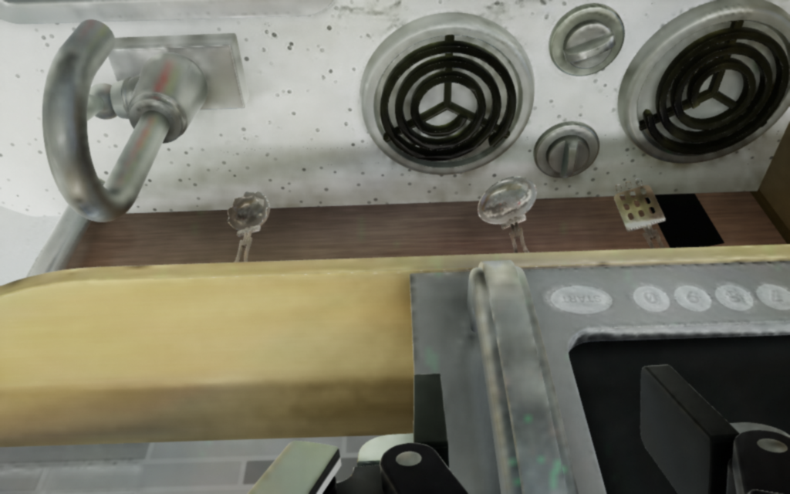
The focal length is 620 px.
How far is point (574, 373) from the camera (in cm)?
23.5
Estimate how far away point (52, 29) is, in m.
0.44
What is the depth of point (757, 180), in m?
0.55
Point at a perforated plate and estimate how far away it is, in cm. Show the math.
Location: (646, 219)
Endpoints: (624, 225), (661, 210)
Span in pixels = sqrt((661 - 624)^2 + (225 - 210)^2) = 40 px
Real span: about 2.7 cm
Distance = focal length * real span / span in pixels = 620 * 2.7 / 40 = 41.9 cm
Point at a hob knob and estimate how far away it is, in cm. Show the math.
Location: (565, 150)
Endpoints: (550, 168), (585, 139)
Span in pixels = sqrt((585 - 550)^2 + (168 - 139)^2) = 45 px
Real span: about 3.6 cm
Distance = focal length * real span / span in pixels = 620 * 3.6 / 45 = 49.6 cm
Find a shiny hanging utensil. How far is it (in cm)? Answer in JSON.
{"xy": [518, 190], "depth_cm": 46.1}
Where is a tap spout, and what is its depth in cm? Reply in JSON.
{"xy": [65, 137], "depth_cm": 28.4}
